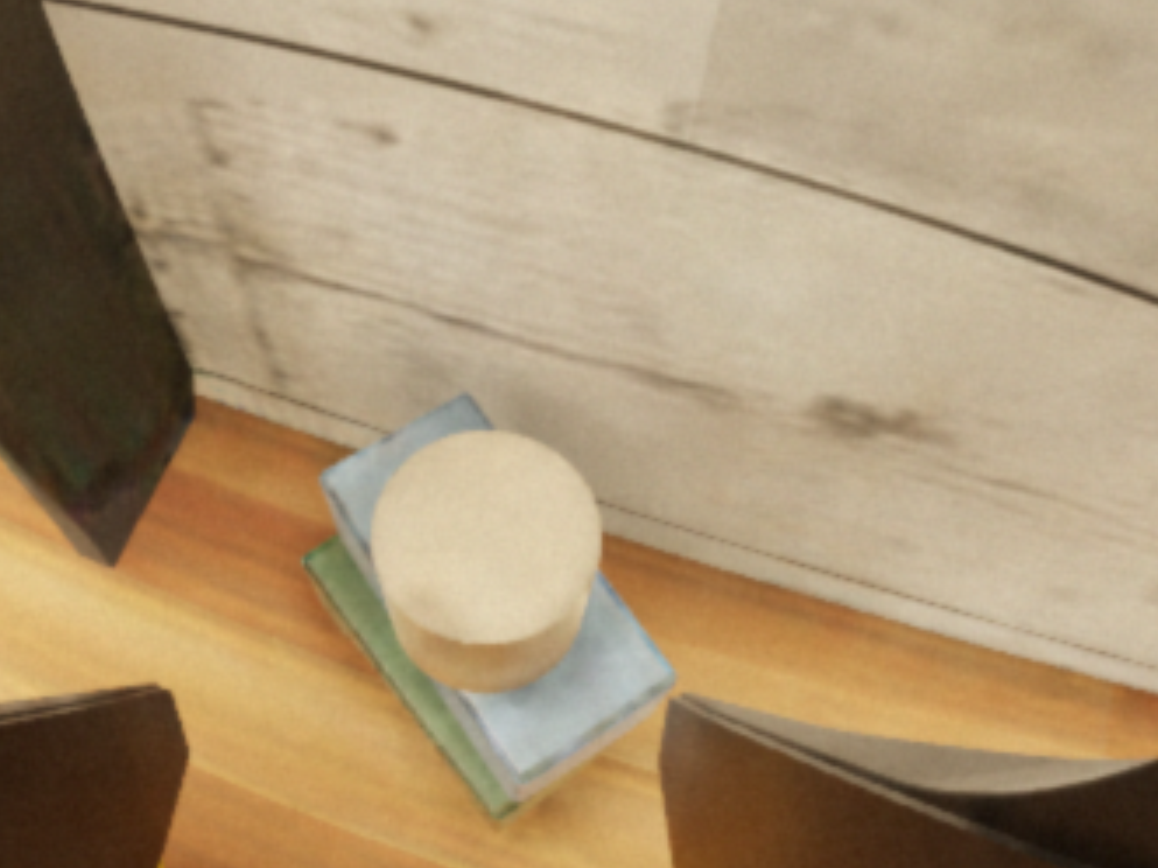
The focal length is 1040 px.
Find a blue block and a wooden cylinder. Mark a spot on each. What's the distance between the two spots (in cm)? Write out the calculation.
Blue block: at (526, 757), depth ≈ 14.1 cm
Wooden cylinder: at (505, 607), depth ≈ 12.3 cm
Difference in the image plane ≈ 2.8 cm
Depth difference = 14.1 − 12.3 = 1.8 cm
Total distance = √(difference in the image plane² + depth difference²) = √(2.8² + 1.8²) = 3.3 cm
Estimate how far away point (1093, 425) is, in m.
0.13
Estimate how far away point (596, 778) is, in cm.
19.4
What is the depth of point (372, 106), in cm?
13.1
